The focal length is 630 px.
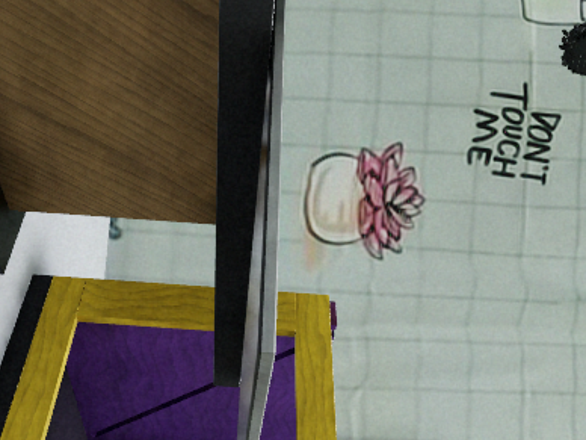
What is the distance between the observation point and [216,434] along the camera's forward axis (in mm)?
384

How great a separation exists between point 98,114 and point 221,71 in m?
0.089

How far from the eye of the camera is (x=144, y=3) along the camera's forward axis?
170 millimetres

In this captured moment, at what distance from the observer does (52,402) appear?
0.252m

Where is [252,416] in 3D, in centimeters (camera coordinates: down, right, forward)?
(3.0, -0.6, 9.8)

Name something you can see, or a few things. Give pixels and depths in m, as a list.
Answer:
- thin rectangular panel (257, 375): 0.086 m

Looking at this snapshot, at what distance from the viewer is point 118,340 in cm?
31.0

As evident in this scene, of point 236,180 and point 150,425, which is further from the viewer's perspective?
point 150,425

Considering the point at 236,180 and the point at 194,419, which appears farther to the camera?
the point at 194,419

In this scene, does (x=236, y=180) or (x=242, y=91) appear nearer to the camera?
(x=242, y=91)

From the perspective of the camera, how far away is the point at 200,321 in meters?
0.286

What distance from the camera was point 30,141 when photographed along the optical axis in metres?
0.210

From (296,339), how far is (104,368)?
113 mm

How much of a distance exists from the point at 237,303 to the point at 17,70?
0.321ft

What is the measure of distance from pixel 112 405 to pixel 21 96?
0.726ft

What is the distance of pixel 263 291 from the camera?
8.5 centimetres

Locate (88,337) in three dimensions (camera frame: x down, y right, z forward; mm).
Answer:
(59, -102, 308)

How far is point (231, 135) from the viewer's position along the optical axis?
13.9 centimetres
